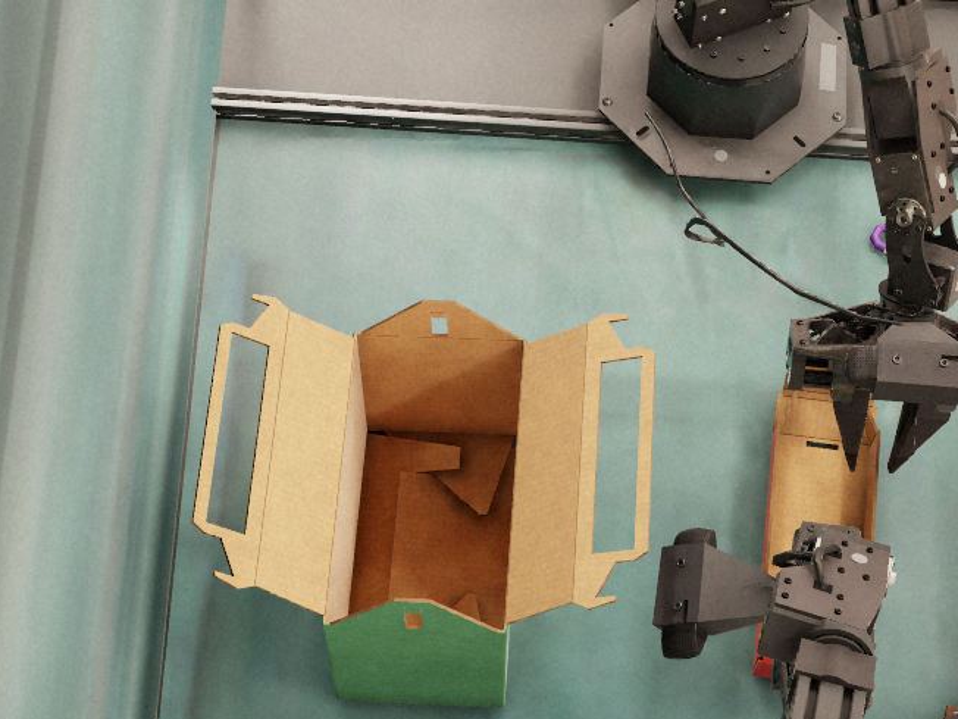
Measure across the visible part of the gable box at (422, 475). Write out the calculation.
True size ≈ 29.6 cm
Edges: (412, 703), (431, 300)
Size in the image = √((431 − 412)² + (703 − 300)²) = 403 px
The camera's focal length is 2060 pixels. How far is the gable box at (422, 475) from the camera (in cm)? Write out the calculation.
Depth = focal length × true size ÷ size in the image = 2060 × 29.6 ÷ 403 = 151.3 cm
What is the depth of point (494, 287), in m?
1.674
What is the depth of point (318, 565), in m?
1.392
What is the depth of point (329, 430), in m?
1.434
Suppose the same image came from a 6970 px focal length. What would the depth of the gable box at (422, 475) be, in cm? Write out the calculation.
Depth = focal length × true size ÷ size in the image = 6970 × 29.6 ÷ 403 = 511.9 cm
